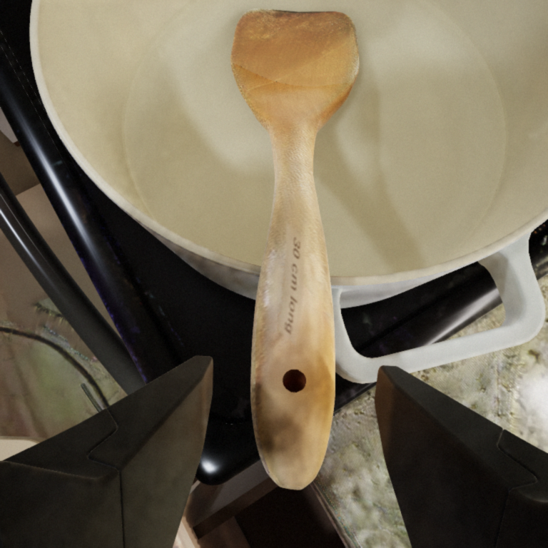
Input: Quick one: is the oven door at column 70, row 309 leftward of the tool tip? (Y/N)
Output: Y.
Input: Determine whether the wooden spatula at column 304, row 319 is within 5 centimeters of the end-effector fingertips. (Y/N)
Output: Y.
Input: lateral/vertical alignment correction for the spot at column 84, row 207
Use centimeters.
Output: 12.6 centimeters left / 1.3 centimeters up.
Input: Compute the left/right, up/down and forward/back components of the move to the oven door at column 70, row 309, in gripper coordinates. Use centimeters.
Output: 15.7 centimeters left / 6.6 centimeters down / 21.8 centimeters forward.
